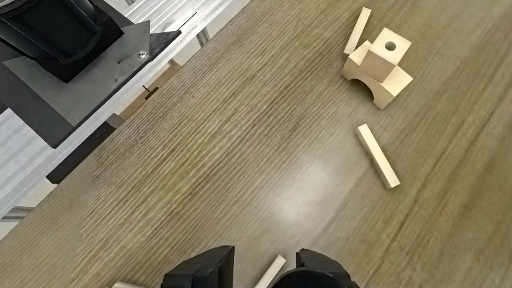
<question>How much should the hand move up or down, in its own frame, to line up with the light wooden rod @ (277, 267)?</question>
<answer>Go 1 inch down.</answer>
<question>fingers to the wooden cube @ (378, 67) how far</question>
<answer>Close to 8 inches.</answer>
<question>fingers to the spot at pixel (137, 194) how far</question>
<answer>Close to 7 inches.</answer>
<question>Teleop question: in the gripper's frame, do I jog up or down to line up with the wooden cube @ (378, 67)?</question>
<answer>The gripper should go up.</answer>
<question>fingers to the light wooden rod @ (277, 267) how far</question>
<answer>Close to 4 inches.</answer>
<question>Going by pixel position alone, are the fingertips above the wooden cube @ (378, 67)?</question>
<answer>No.</answer>
